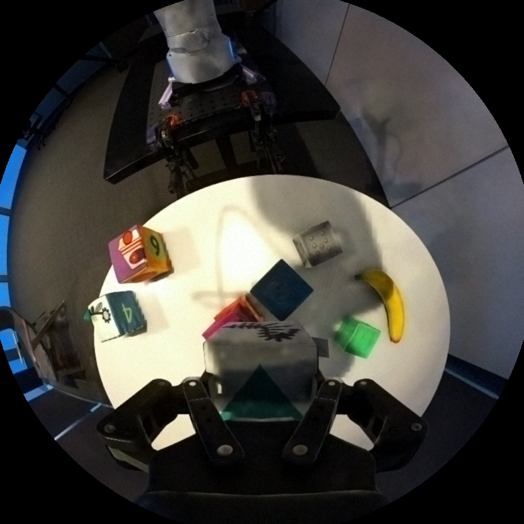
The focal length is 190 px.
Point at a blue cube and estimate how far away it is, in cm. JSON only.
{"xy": [274, 292], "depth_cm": 21.7}
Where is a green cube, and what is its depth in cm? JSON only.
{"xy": [364, 336], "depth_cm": 26.5}
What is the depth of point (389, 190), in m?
0.99
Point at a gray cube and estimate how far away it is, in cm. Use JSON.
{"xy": [310, 246], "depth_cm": 27.3}
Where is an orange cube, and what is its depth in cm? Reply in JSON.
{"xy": [256, 314], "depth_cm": 30.5}
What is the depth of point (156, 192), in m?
1.10
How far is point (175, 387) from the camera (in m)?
0.09
